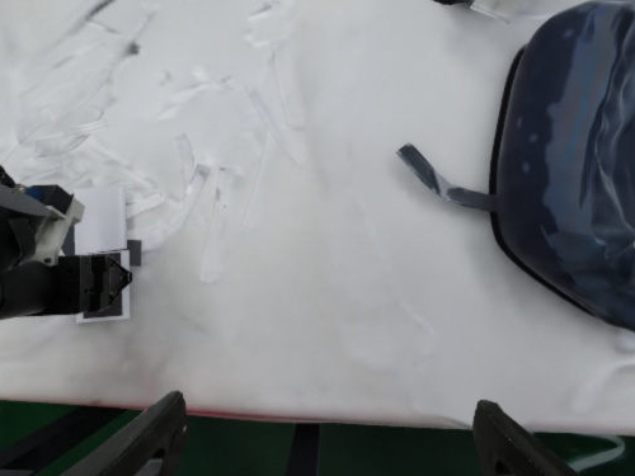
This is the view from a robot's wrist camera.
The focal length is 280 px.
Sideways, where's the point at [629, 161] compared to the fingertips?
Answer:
right: 13.5 inches
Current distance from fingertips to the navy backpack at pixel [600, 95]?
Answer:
15.8 inches
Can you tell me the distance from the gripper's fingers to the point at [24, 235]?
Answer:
11.0 inches
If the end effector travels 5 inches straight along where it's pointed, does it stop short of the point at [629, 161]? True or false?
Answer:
true
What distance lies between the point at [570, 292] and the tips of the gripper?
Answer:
15.1 inches
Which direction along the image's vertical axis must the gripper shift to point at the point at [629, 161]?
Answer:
up
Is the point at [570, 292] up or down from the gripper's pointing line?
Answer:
down
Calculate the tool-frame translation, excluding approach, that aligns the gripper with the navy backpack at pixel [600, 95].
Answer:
right: 10.9 inches; up: 4.5 inches
